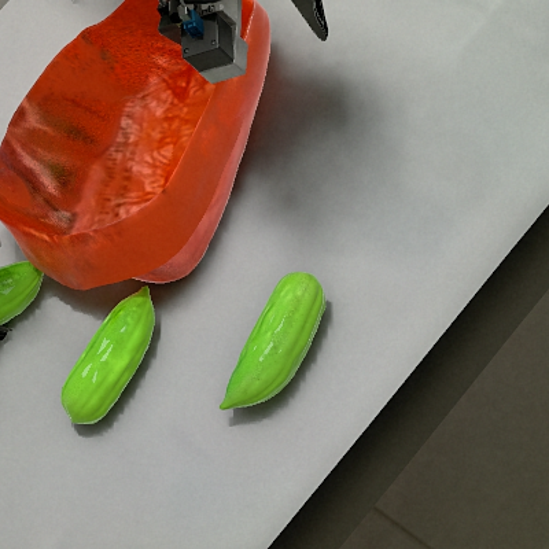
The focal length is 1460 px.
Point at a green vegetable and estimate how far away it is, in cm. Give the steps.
Pixel: (88, 391)
Edge pixels: (71, 420), (150, 296)
Apparent span = √((150 - 71)² + (420 - 296)²) = 147 px
Physical span ≈ 12.0 cm
Depth = focal length · physical span / apparent span = 1460 · 12.0 / 147 = 119.2 cm
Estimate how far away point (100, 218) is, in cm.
129.4
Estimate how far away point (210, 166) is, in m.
1.193
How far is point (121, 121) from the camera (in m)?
1.335
